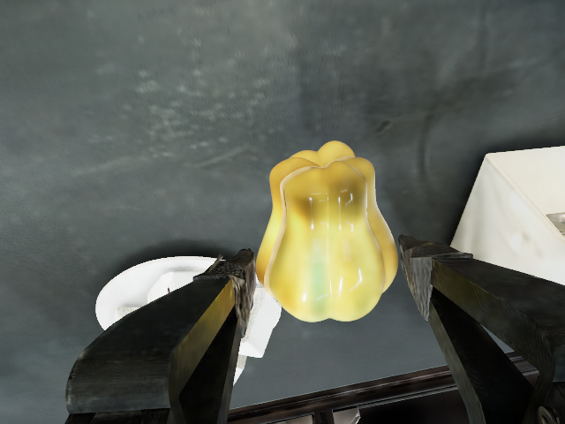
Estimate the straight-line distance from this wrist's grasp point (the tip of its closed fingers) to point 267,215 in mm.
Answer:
85

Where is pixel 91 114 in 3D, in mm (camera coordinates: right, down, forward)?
(-86, -44, 178)

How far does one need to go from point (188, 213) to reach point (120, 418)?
0.518 ft

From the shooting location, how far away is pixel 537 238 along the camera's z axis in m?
0.17

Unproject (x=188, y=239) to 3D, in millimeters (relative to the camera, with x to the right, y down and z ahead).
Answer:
(-57, 17, 239)

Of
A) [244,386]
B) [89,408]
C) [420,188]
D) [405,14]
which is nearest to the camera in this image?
[89,408]

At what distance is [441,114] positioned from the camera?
0.628 ft

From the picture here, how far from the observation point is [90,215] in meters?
0.22

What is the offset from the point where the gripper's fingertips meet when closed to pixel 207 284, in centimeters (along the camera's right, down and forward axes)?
(-3.9, 0.6, -3.6)

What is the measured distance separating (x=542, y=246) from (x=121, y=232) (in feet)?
0.72

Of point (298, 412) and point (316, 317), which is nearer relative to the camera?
point (316, 317)

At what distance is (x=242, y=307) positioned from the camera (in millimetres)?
128

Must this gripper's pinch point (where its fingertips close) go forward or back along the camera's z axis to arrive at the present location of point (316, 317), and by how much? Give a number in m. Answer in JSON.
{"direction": "back", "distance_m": 0.019}

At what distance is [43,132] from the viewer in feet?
0.60

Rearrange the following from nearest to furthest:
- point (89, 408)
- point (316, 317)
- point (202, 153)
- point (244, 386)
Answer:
1. point (89, 408)
2. point (316, 317)
3. point (202, 153)
4. point (244, 386)

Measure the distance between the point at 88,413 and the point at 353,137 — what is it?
0.16 meters

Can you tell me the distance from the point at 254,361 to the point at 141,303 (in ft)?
0.44

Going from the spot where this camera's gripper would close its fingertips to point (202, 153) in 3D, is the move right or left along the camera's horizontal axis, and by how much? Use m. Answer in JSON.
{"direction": "left", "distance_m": 0.057}

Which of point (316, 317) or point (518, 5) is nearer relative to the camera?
point (316, 317)

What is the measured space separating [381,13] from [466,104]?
67 millimetres

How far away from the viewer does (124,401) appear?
2.87 inches

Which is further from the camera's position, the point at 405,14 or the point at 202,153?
the point at 202,153

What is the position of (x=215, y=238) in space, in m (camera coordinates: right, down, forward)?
(-0.041, 0.016, 0.240)

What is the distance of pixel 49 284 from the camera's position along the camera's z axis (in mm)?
257

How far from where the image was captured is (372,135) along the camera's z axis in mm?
197

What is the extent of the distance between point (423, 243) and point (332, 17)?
0.321ft

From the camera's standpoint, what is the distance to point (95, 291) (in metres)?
0.27
